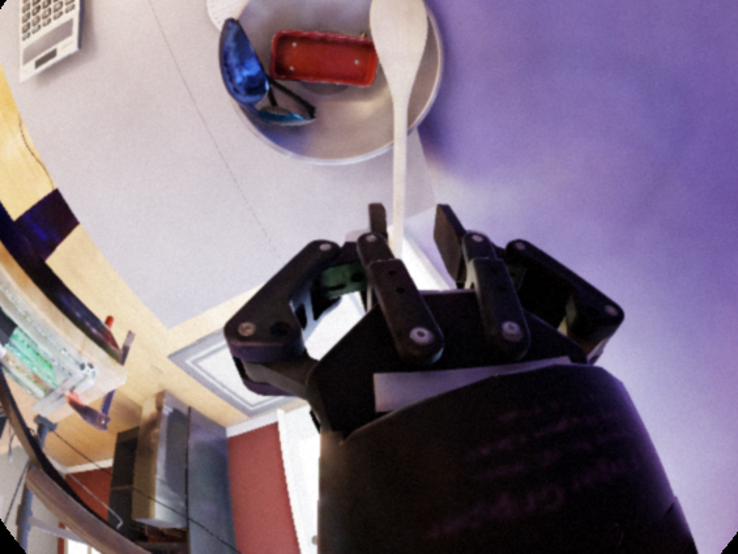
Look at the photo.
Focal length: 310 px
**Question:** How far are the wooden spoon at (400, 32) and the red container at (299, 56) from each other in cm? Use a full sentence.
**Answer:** The distance of the wooden spoon at (400, 32) from the red container at (299, 56) is about 9.9 cm.

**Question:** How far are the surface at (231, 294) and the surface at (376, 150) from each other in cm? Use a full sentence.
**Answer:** The distance of the surface at (231, 294) from the surface at (376, 150) is about 28.0 cm.

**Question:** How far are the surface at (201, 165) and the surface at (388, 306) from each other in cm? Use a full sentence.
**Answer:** The distance of the surface at (201, 165) from the surface at (388, 306) is about 31.7 cm.

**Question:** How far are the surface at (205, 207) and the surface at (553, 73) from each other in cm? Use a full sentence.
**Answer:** The distance of the surface at (205, 207) from the surface at (553, 73) is about 36.4 cm.

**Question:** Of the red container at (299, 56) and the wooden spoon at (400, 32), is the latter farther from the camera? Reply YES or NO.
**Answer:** NO

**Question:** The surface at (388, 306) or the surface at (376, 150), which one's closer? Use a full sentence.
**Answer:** The nearer to the camera, of the surface at (376, 150) and the surface at (388, 306), is the surface at (388, 306).

